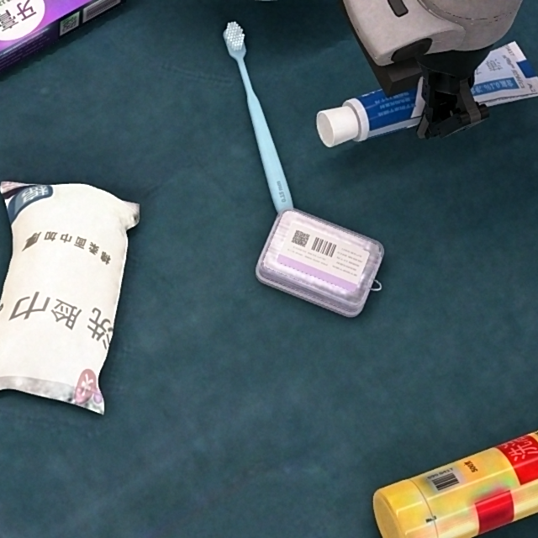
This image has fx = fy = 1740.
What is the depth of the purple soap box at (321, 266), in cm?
146.1
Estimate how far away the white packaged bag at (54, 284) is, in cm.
145.5
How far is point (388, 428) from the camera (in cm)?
140.8
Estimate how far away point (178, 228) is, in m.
1.467
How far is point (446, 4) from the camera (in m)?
1.259
